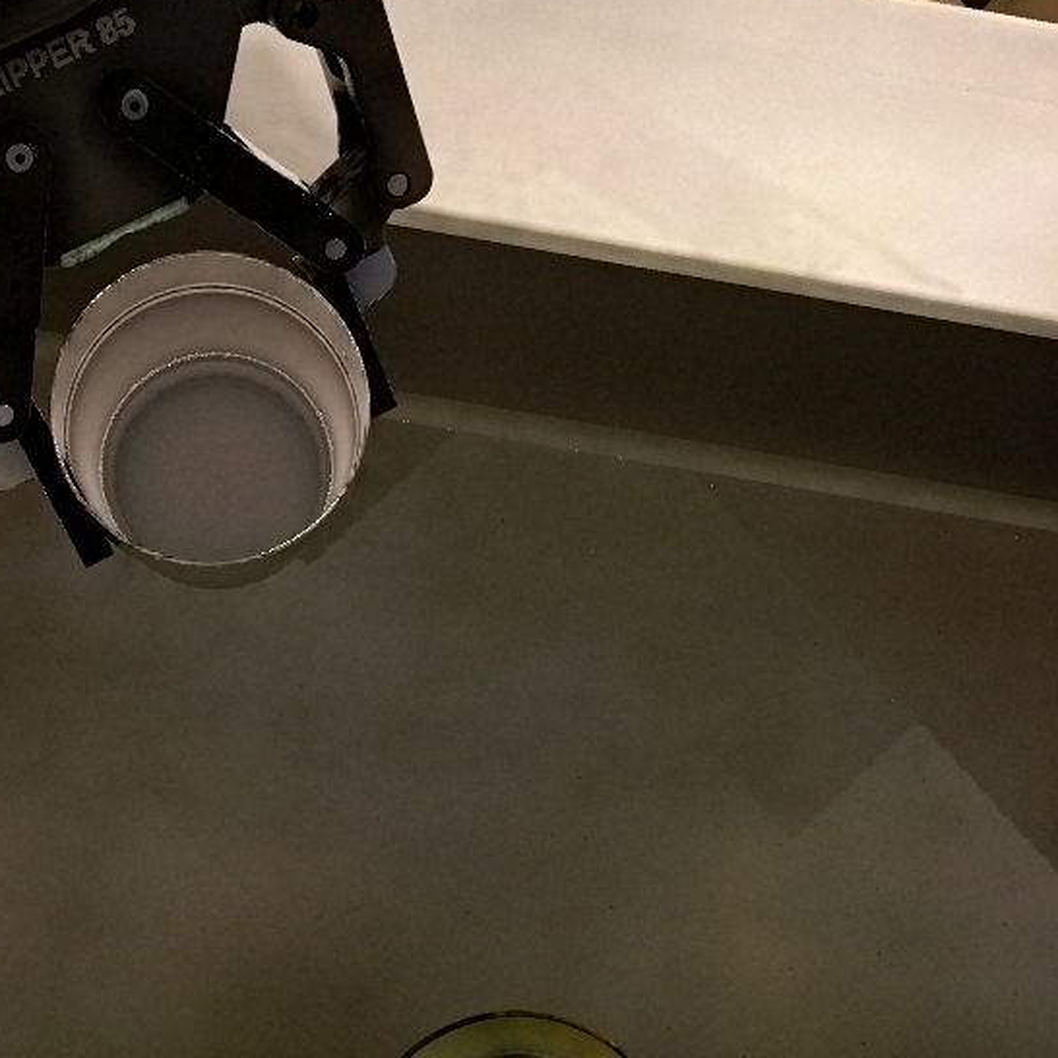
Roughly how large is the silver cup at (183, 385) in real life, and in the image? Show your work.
Actual size ≈ 7.2 cm
Edge pixels: (95, 297), (325, 527)
Size in the image = sqrt((325 - 95)^2 + (527 - 297)^2) = 325 px
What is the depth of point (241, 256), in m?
0.505
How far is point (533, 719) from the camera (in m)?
0.851
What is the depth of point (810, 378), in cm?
74.0
